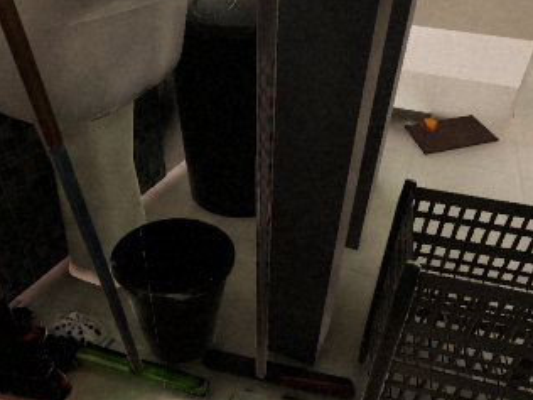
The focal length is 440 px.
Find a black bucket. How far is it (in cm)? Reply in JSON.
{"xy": [184, 279], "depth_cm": 112.3}
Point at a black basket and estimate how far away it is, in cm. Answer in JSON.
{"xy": [407, 272], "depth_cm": 59.3}
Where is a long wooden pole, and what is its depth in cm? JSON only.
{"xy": [80, 211], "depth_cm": 65.6}
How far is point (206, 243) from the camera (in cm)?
105.6
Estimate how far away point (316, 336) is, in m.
0.988
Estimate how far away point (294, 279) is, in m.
0.920
